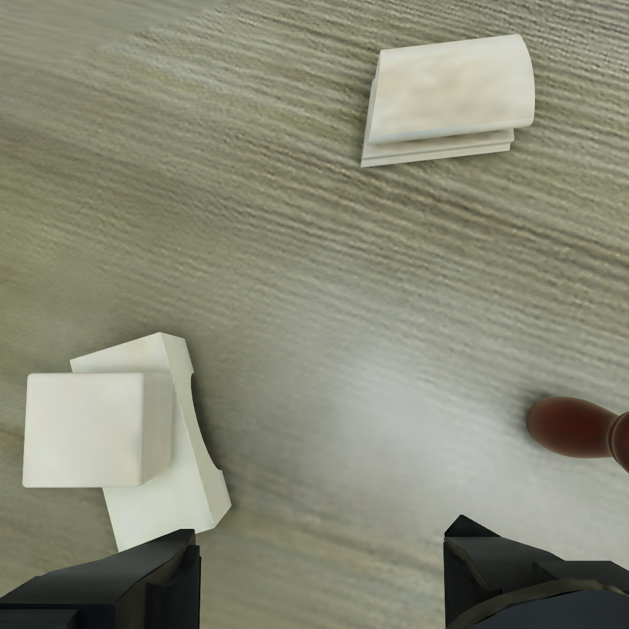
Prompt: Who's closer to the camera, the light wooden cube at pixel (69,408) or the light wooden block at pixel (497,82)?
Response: It looks like the light wooden cube is nearer.

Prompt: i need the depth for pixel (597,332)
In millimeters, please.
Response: I'd say 199 mm.

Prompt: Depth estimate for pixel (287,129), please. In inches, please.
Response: The camera is 8.3 in from pixel (287,129).

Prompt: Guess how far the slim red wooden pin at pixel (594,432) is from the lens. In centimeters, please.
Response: It's roughly 15.2 cm from the lens.

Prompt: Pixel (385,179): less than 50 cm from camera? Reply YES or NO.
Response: YES.

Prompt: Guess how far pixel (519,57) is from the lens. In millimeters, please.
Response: Pixel (519,57) sits about 180 mm away.

